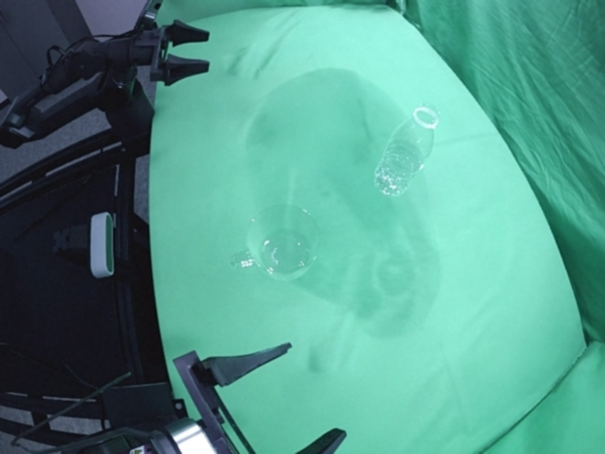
1. Need depth of the clear water bottle at pixel x=399, y=165 from the camera. (in inches) Digits only.
14.0
2. What's nearer the camera in this picture, the spot at x=277, y=115 or the clear glass at pixel x=275, y=242?
clear glass at pixel x=275, y=242
3. How far from the camera would you say the spot at x=434, y=67 is (inches)? Digits only.
23.1
4. Please tell me the depth of the spot at x=204, y=109 as seen from the camera. (in inches) Digits only.
19.9
5. Not the pixel distance, the real one: how far is the spot at x=277, y=115 from the clear glass at pixel x=275, y=242 (inches)? Digits only.
9.9
